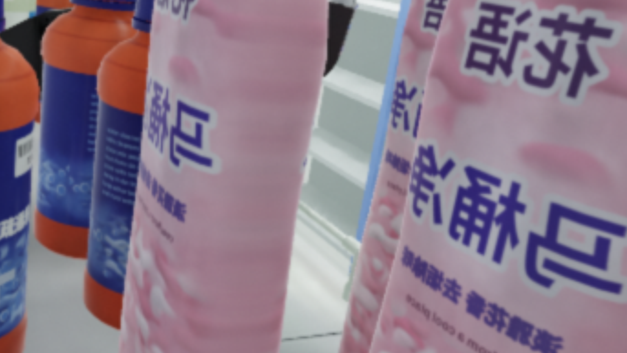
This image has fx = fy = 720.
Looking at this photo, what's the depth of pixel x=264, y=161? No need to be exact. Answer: Around 21cm.
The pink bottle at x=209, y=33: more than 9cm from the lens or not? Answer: Yes
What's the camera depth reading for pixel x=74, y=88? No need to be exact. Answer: Close to 38cm.
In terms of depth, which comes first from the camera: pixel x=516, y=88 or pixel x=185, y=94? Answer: Closer: pixel x=516, y=88
